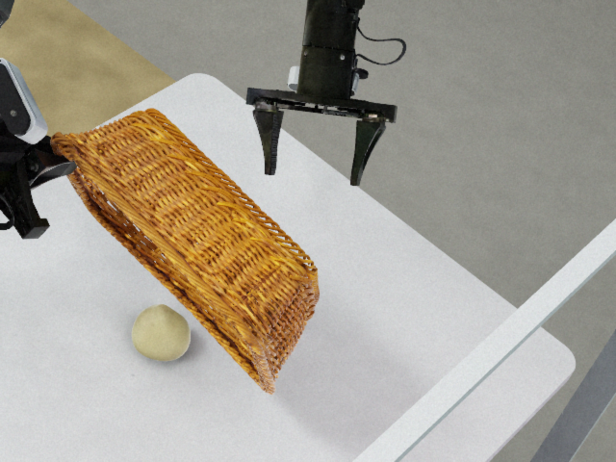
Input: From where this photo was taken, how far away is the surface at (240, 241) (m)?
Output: That's 1.40 metres.
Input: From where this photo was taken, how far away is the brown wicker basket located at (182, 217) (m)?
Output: That's 1.40 metres.
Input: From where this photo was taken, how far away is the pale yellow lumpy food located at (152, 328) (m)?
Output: That's 1.58 metres.
